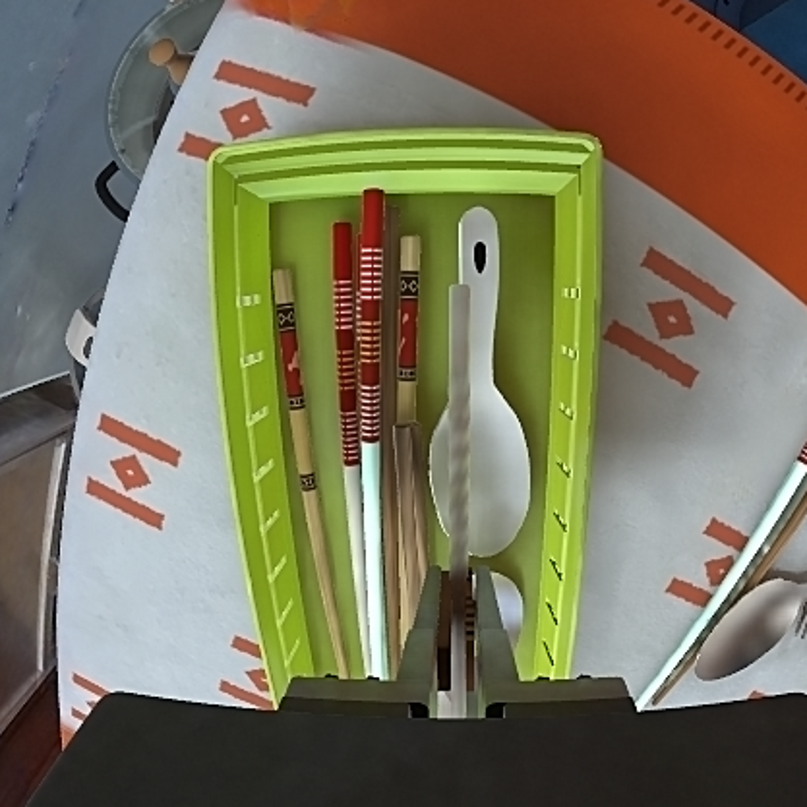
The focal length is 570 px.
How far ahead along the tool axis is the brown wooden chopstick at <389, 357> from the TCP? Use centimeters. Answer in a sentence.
Along the tool axis, the brown wooden chopstick at <389, 357> sits beyond the tool tip by 5.3 centimeters.
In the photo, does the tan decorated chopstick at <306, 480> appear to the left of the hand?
yep
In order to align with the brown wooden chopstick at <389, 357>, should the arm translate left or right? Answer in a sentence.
In this image, the brown wooden chopstick at <389, 357> sits on the gripper's left.
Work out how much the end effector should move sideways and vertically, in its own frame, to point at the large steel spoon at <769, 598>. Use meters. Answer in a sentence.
The sideways and vertical offset from the gripper's axis to the large steel spoon at <769, 598> is 0.151 meters right and 0.050 meters down.
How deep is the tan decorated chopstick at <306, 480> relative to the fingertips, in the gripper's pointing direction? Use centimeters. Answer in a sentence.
Projected onto the approach axis, the distance from the fingertips to the tan decorated chopstick at <306, 480> comes to 5.3 centimeters.
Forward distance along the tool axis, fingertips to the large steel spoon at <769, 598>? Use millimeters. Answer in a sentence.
The gripper's remaining advance to be level with the large steel spoon at <769, 598> is 66 millimeters.
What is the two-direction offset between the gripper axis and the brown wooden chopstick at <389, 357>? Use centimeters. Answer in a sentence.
Aligning the claw with the brown wooden chopstick at <389, 357> in gripper coordinates takes 2.4 centimeters left and 6.1 centimeters up.
